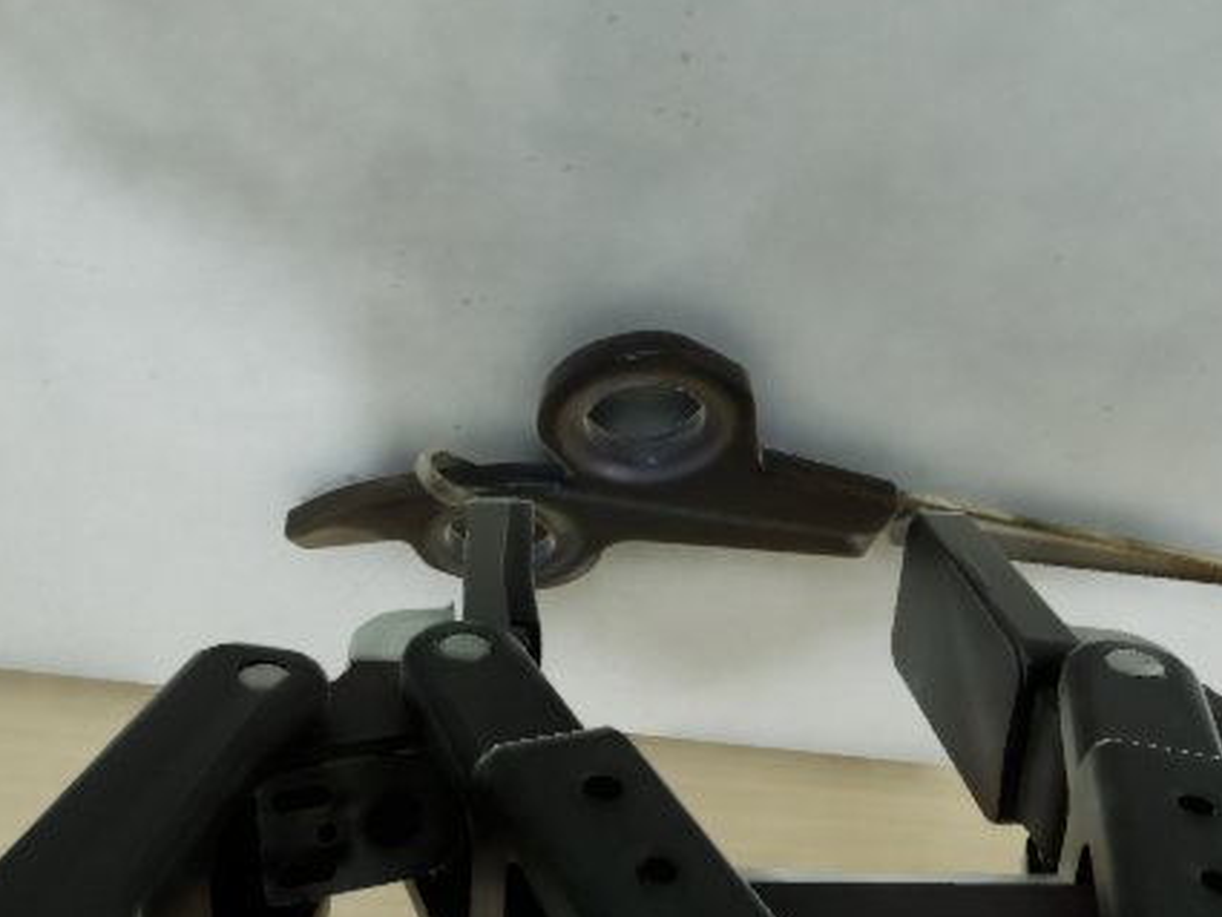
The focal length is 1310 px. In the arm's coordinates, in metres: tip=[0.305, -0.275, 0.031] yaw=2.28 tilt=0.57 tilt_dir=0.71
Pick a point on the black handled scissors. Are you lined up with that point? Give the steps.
Black handled scissors: at (596, 478)
Going straight down, the gripper lands at: (698, 457)
Offset right in the picture ≈ -0.014 m
Offset up in the picture ≈ -0.006 m
Picture right, in the arm's axes = (cos(yaw), sin(yaw)) = (cos(2.28), sin(2.28)) = (-0.651, 0.759)
Picture up, in the arm's axes = (-sin(yaw), cos(yaw)) = (-0.759, -0.651)
Move = offset right * picture right + offset up * picture up = -0.014 * (-0.651, 0.759) + (-0.006) * (-0.759, -0.651) = (0.014, -0.007) m
Goal = tip + move = (0.305, -0.275) + (0.014, -0.007) = (0.319, -0.282) m
Distance to move = sqrt(0.014^2 + (-0.007)^2) = 0.016 m
Lined up (within 0.02 m)? 0.016 < 0.02, so yes
